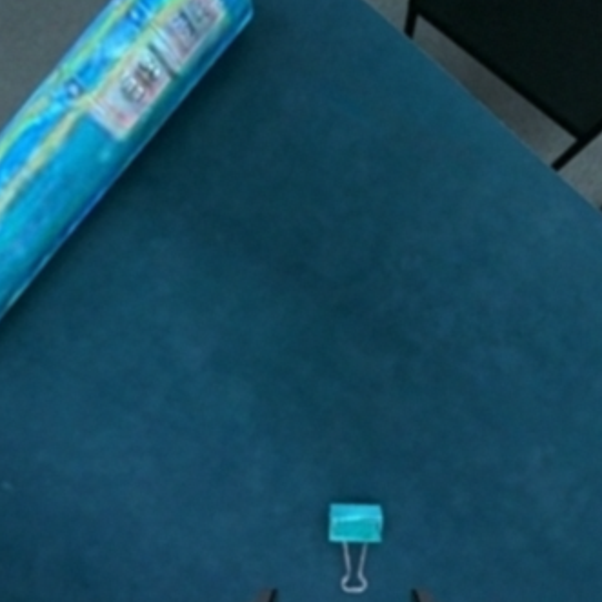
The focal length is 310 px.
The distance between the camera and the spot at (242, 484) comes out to one hundred ninety millimetres.
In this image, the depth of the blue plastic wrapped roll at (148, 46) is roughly two hundred nine millimetres.
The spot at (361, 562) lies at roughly one hundred sixty-four millimetres from the camera.
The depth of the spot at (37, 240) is two hundred thirteen millimetres.
